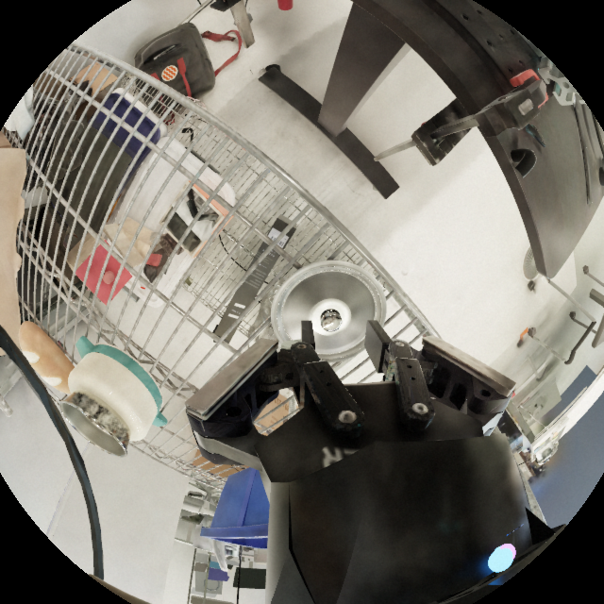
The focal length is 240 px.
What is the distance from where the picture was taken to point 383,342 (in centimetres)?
13.1

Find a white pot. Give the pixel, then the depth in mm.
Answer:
(120, 386), 188 mm

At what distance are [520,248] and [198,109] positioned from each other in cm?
144.3

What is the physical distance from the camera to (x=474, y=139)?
656 millimetres

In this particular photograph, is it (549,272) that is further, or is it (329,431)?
(549,272)

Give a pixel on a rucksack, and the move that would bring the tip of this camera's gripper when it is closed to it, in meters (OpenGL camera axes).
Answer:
(192, 78), offset (-0.409, 0.806, -0.343)

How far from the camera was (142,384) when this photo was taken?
217mm

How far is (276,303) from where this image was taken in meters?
0.190

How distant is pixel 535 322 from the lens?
1082 mm

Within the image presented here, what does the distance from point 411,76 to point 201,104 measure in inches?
31.63

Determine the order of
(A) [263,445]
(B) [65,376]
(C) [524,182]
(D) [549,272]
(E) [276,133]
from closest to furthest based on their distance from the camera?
(A) [263,445]
(C) [524,182]
(D) [549,272]
(B) [65,376]
(E) [276,133]

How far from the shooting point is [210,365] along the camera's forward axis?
3.785 ft

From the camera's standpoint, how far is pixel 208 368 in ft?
3.817

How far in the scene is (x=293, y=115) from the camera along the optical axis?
26.14 inches

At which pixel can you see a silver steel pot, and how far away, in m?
(95, 430), 0.195 m

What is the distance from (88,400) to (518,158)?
16.92 inches

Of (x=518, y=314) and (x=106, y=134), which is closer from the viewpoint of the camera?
(x=106, y=134)

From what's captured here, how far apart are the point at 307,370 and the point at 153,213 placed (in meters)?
0.662

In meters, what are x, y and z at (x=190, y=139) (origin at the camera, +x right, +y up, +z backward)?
(-0.419, 0.611, -0.683)

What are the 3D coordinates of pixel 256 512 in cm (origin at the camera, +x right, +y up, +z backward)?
(-6.0, -27.6, -22.3)
